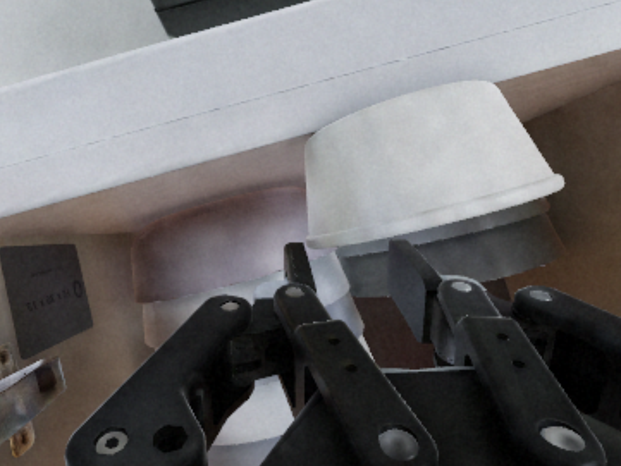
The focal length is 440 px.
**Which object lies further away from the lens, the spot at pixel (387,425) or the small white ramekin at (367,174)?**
the small white ramekin at (367,174)

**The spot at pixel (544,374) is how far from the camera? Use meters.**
The depth is 0.092 meters.

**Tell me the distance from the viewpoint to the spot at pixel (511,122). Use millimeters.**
149 millimeters from the camera.

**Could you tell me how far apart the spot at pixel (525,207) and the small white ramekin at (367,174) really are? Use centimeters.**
I get 22.2 centimeters.

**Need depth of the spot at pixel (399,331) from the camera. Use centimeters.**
About 50.0 centimeters.

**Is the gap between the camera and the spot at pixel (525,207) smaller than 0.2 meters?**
No

